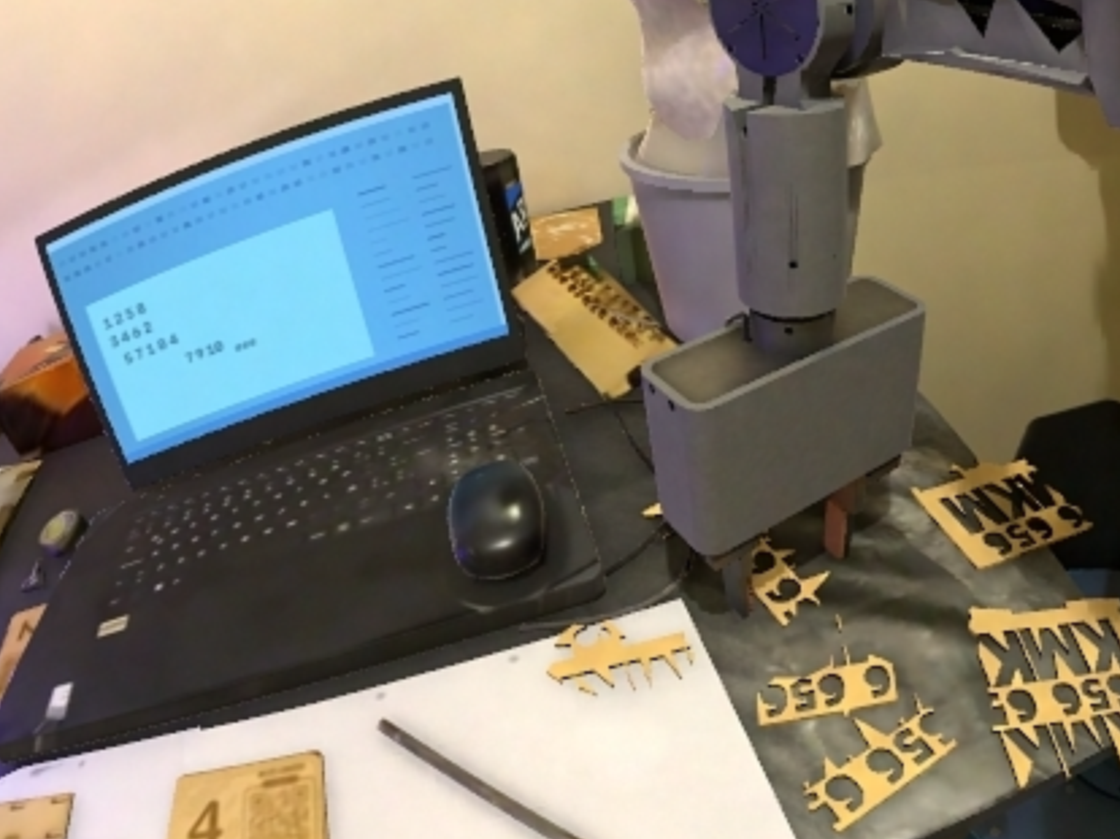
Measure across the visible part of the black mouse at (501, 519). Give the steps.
Actual span ≈ 5.5 cm
Edge pixels: (449, 519), (543, 519)
Span in the image = 543 - 449 = 94 px
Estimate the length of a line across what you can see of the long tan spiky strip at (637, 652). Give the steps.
Actual span ≈ 7.5 cm
Edge pixels: (552, 664), (689, 645)
Span in the image = √((689 - 552)² + (664 - 645)²) = 138 px
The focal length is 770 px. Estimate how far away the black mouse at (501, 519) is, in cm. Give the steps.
Depth = focal length · actual span / span in the image = 770 · 5.5 / 94 = 45.1 cm
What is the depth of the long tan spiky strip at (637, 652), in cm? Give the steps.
Depth = focal length · actual span / span in the image = 770 · 7.5 / 138 = 41.8 cm
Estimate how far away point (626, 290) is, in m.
0.73
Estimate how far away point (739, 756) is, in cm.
35.6
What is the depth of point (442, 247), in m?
0.56
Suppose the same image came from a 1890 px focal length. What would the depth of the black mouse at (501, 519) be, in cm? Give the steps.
Depth = focal length · actual span / span in the image = 1890 · 5.5 / 94 = 110.6 cm
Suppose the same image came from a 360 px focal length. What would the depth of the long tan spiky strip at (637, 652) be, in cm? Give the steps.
Depth = focal length · actual span / span in the image = 360 · 7.5 / 138 = 19.6 cm
